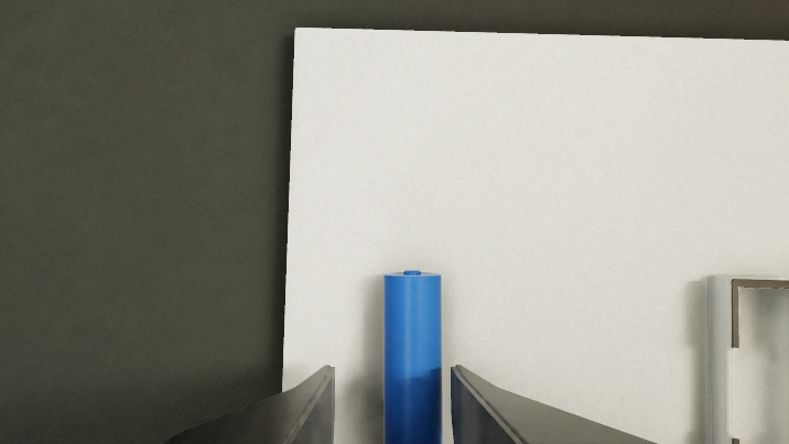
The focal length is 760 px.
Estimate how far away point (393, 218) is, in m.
0.199
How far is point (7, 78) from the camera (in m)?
0.208
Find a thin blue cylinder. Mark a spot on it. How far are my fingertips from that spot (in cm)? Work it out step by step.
Where the fingertips would meet: at (392, 391), depth ≈ 18.3 cm
Thin blue cylinder: at (413, 375), depth ≈ 18.1 cm
Ahead = object depth − fingertip depth = 18.1 − 18.3 = -0.2 cm
Right of the fingertips ≈ 0.5 cm
Down from the fingertips ≈ -0.5 cm
Distance = √(ahead² + right² + down²) = √((-0.2)² + 0.5² + (-0.5)²) = 0.7 cm
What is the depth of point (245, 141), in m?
0.207
